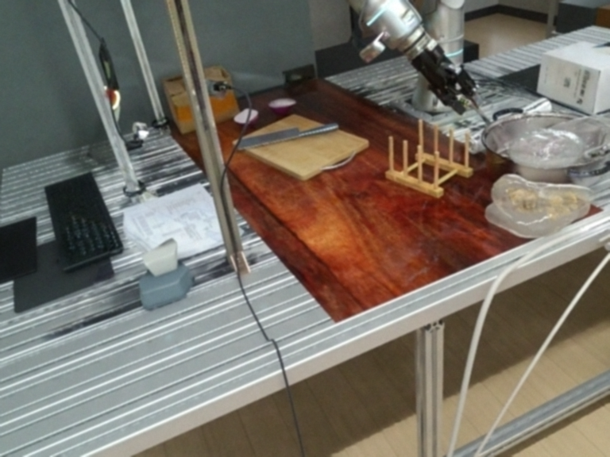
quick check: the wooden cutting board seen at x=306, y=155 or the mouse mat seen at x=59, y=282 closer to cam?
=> The mouse mat
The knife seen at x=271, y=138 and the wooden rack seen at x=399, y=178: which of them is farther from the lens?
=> The knife
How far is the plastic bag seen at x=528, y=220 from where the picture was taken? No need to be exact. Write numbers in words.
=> Three feet
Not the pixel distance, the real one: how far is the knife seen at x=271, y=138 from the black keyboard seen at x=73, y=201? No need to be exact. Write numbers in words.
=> Two feet
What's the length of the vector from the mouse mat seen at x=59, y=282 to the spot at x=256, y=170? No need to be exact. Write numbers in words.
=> Two feet
